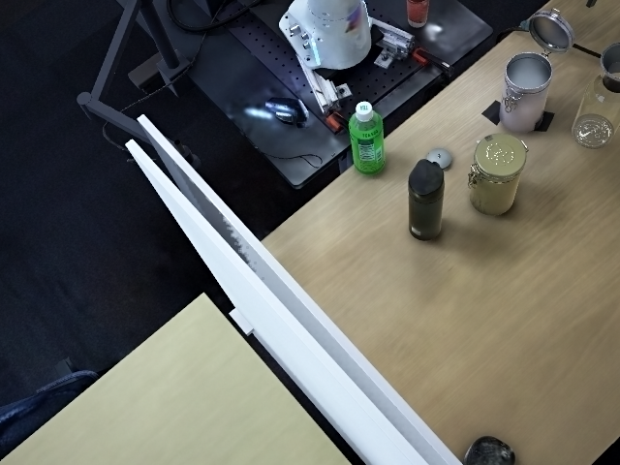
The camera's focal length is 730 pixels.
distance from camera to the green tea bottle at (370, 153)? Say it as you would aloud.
Five feet.
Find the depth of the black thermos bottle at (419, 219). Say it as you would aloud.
Five feet.
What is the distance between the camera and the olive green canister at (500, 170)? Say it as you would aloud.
Four feet.
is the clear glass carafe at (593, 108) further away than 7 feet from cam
No.
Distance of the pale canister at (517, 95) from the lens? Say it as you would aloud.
Five feet.
